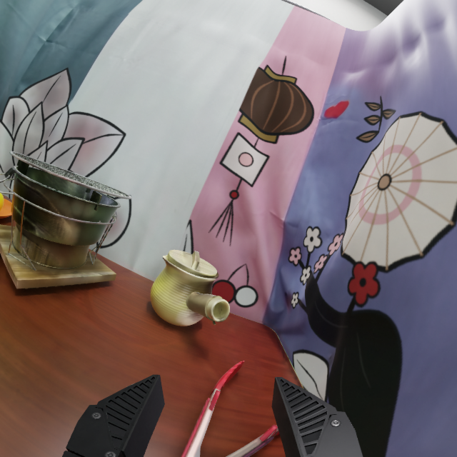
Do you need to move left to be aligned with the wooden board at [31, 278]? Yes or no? Yes
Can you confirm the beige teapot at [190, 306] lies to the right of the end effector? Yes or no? No
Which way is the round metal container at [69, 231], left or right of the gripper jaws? left
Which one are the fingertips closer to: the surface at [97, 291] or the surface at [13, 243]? surface at [97, 291]
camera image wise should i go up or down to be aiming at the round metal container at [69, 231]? up
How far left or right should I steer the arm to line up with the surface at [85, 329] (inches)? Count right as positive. -8
